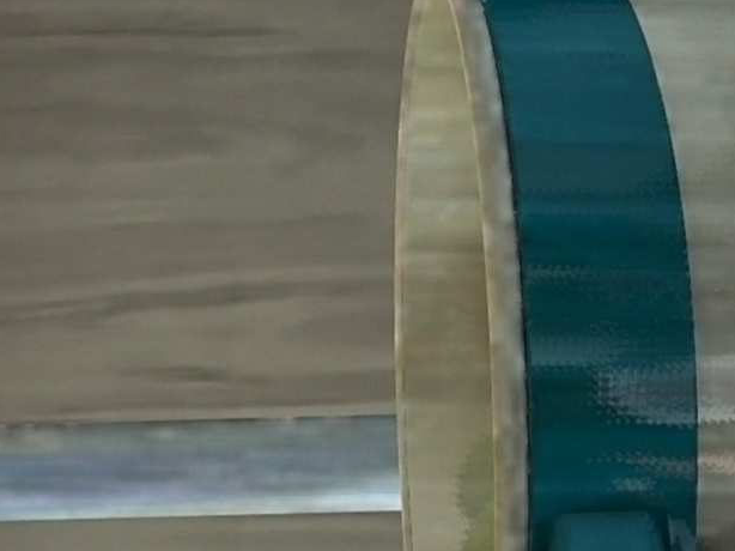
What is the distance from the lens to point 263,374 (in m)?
1.492

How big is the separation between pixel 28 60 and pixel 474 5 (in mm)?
1348

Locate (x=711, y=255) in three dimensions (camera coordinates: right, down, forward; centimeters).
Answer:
(3.7, -0.2, 17.5)

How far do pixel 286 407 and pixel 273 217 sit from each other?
180mm

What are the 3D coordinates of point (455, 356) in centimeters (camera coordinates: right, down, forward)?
(1.6, 1.5, 29.1)

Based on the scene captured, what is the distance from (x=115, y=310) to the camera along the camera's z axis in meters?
1.486

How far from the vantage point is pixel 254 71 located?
1.504 metres

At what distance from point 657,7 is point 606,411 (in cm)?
5.5

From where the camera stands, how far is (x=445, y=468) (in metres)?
0.288

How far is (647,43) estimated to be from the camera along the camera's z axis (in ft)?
0.625

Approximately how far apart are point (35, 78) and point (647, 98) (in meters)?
1.362

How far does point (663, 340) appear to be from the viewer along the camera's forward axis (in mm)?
172

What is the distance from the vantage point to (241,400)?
4.888 feet

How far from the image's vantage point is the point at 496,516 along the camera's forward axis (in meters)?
0.171

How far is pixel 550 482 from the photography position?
0.170 meters

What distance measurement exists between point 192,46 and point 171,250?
19.3 centimetres

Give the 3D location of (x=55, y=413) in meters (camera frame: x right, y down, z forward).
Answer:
(-0.294, 0.130, 1.478)
